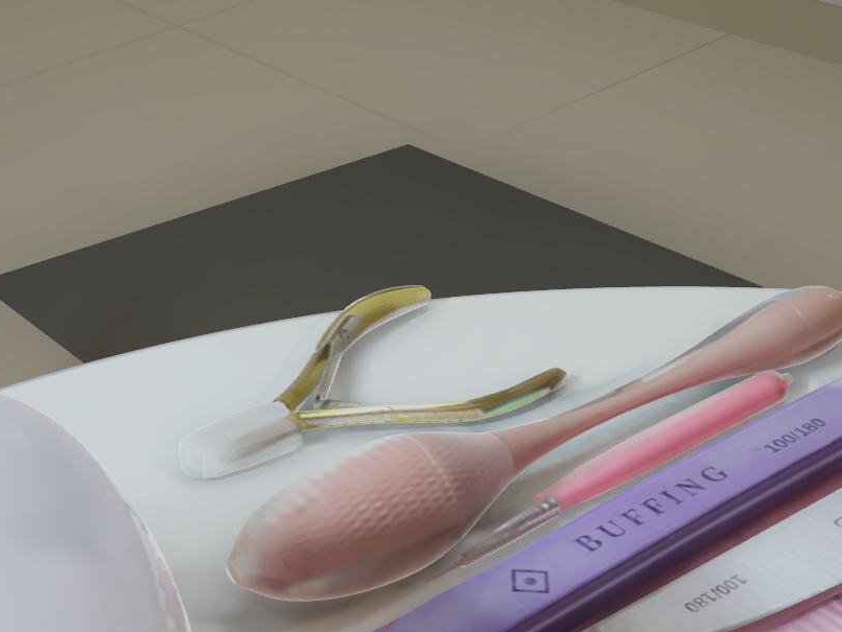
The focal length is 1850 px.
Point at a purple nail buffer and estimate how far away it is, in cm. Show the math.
Position in the image: (726, 487)
Edges: (595, 507), (642, 587)
Span in pixels = sqrt((642 - 595)^2 + (587 - 507)^2) = 93 px
True span ≈ 2.2 cm
Depth = focal length * true span / span in pixels = 1850 * 2.2 / 93 = 43.8 cm
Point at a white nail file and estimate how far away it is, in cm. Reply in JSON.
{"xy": [696, 599], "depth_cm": 43.3}
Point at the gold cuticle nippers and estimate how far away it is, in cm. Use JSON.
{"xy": [282, 429], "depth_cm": 49.1}
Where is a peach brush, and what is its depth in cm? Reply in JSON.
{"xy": [415, 517], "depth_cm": 43.4}
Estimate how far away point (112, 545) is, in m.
0.309
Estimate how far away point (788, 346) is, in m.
0.510
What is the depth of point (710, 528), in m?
0.452
